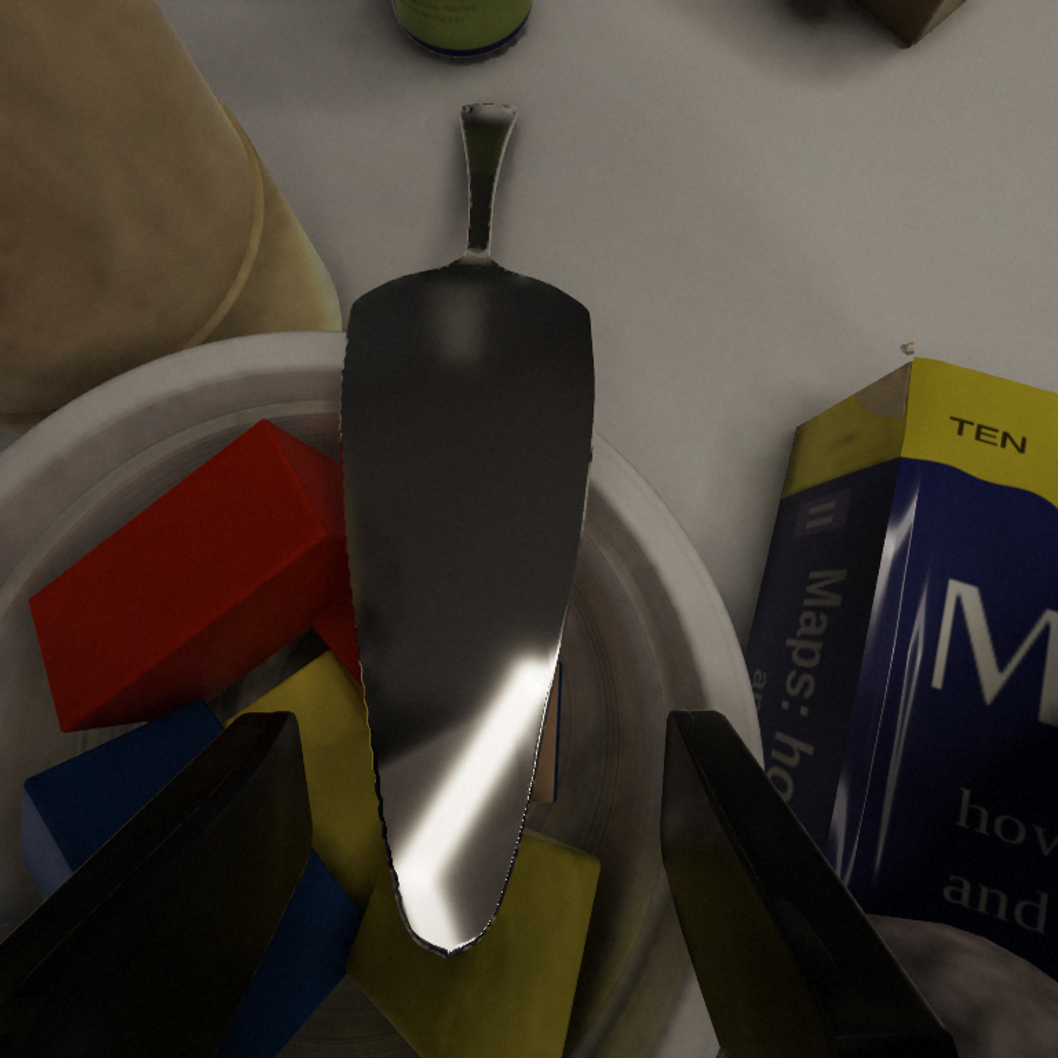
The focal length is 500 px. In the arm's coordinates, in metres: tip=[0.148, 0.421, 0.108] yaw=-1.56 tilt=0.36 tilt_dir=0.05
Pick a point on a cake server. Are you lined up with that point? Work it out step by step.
Cake server: pixel (441, 503)
Spot straight below the gripper: (502, 714)
Offset right in the image ≈ -0.008 m
Offset up in the image ≈ 0.037 m
Image right, in the arm's axes = (cos(yaw), sin(yaw)) = (cos(-1.56), sin(-1.56)) = (0.011, -1.000)
Image up, in the arm's axes = (-sin(yaw), cos(yaw)) = (1.000, 0.011)
Move = offset right × image right + offset up × image up = -0.008 × (0.011, -1.000) + 0.037 × (1.000, 0.011) = (0.037, 0.008) m
New position = tip + move = (0.148, 0.421) + (0.037, 0.008) = (0.185, 0.429) m
Distance to move = √(0.037² + 0.008²) = 0.038 m
Lined up (within 0.02 m)? 0.038 ≥ 0.02, so no
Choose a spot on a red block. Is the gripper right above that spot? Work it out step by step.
Red block: pixel (186, 582)
Spot straight below the gripper: (502, 714)
Offset right in the image ≈ -0.055 m
Offset up in the image ≈ 0.026 m
Image right, in the arm's axes = (cos(yaw), sin(yaw)) = (cos(-1.56), sin(-1.56)) = (0.011, -1.000)
Image up, in the arm's axes = (-sin(yaw), cos(yaw)) = (1.000, 0.011)
Move = offset right × image right + offset up × image up = -0.055 × (0.011, -1.000) + 0.026 × (1.000, 0.011) = (0.025, 0.055) m
New position = tip + move = (0.148, 0.421) + (0.025, 0.055) = (0.173, 0.476) m
Distance to move = √(0.025² + 0.055²) = 0.060 m
Lined up (within 0.02 m)? 0.060 ≥ 0.02, so no
